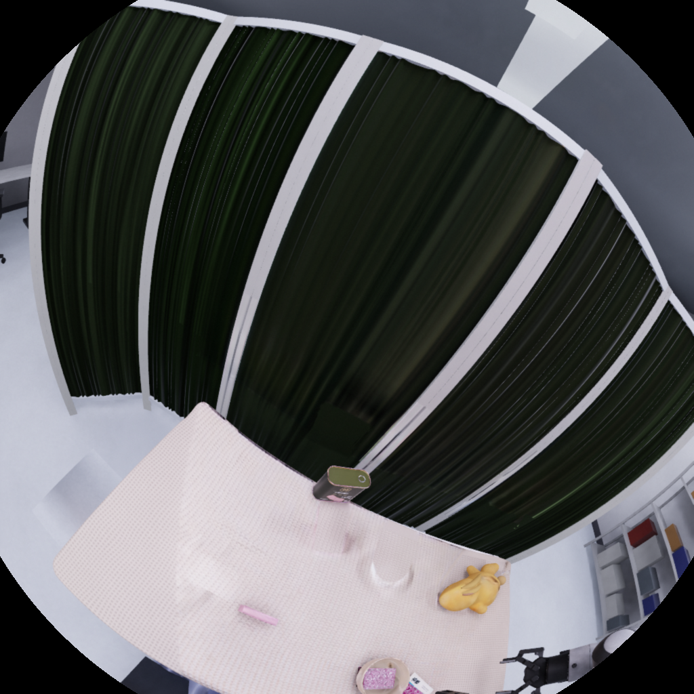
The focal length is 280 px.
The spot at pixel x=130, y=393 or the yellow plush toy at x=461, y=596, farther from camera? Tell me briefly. The spot at pixel x=130, y=393 is more distant.
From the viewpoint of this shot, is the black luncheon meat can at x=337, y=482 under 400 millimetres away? Nope.
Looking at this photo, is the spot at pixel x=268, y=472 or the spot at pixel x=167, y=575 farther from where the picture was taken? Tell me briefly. The spot at pixel x=268, y=472 is the farther one.
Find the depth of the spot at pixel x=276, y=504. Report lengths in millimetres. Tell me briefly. Approximately 596 millimetres.
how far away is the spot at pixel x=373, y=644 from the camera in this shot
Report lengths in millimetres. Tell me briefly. About 375 millimetres from the camera.
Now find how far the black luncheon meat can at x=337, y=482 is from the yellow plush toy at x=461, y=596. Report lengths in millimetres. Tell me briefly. About 469 millimetres, straight-line.
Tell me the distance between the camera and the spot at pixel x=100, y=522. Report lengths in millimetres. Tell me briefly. About 334 millimetres.
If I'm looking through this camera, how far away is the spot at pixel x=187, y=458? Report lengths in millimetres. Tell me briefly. It's 571 millimetres away.
